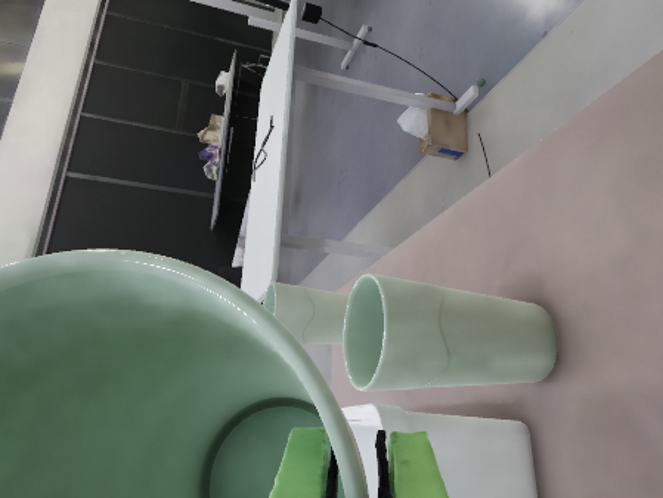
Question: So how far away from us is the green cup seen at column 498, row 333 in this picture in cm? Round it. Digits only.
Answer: 41

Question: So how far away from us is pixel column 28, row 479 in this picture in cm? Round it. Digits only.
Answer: 13

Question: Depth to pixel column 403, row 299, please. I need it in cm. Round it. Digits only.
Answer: 39

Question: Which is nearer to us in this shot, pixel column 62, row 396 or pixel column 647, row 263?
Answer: pixel column 62, row 396

